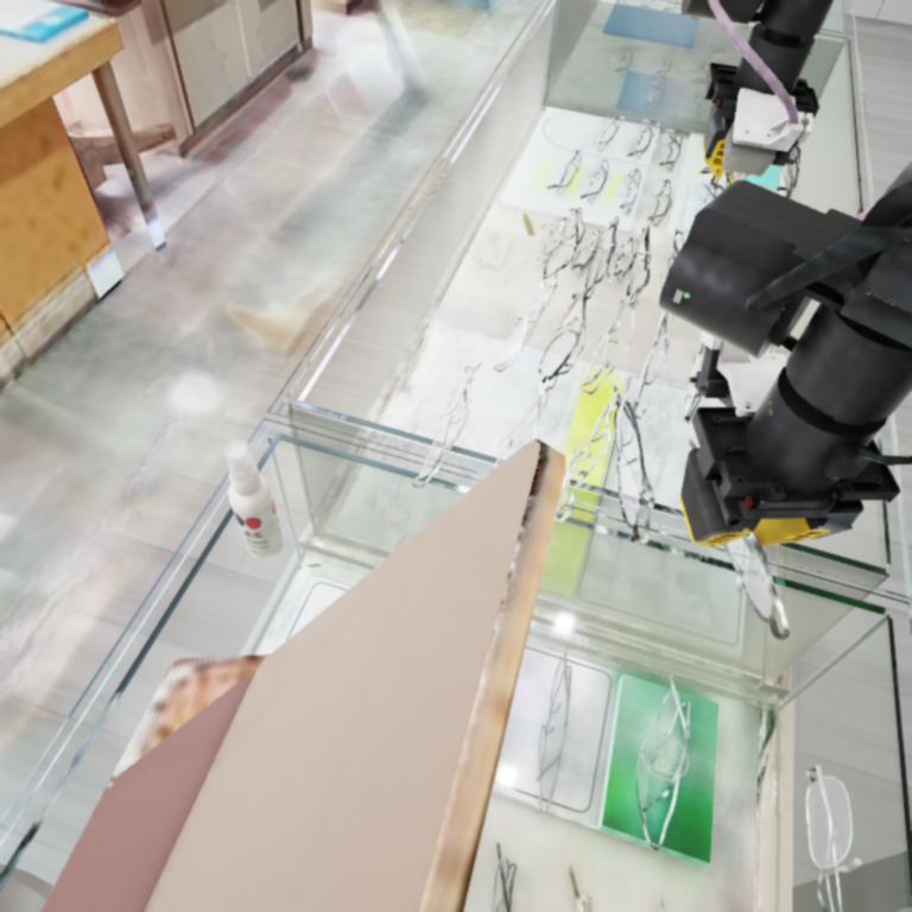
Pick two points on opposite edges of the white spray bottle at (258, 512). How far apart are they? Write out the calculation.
True span ≈ 2.9 cm
Endpoints: (236, 520), (276, 506)
Span in the image = √((276 - 236)² + (520 - 506)²) = 42 px
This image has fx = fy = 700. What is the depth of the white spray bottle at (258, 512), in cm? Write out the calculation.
Depth = focal length × true span / span in the image = 700 × 2.9 / 42 = 48.3 cm
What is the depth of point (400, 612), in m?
0.279
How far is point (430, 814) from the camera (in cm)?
17.9
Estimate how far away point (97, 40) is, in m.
1.684
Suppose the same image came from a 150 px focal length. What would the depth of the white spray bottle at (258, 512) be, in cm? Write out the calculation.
Depth = focal length × true span / span in the image = 150 × 2.9 / 42 = 10.4 cm
